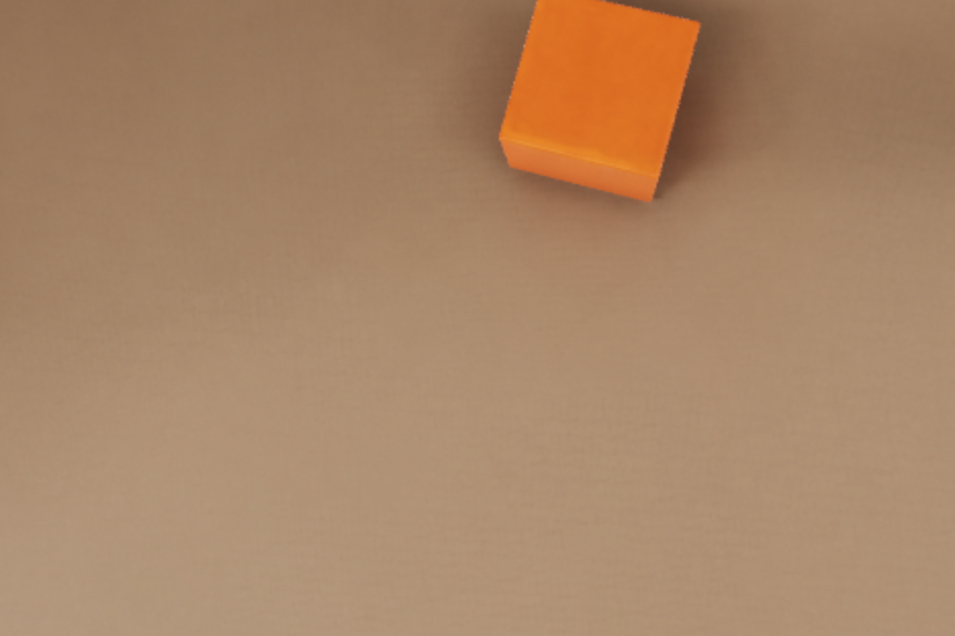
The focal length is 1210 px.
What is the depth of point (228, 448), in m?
0.423
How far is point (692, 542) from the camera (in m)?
0.390
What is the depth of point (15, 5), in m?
0.462
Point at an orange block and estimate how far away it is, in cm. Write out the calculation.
Pixel: (563, 127)
Opposite edges: (517, 70), (676, 113)
Span in the image = sqrt((676 - 517)^2 + (113 - 70)^2) = 165 px
True span: about 4.9 cm
Distance from the camera = focal length * true span / span in the image = 1210 * 4.9 / 165 = 35.9 cm
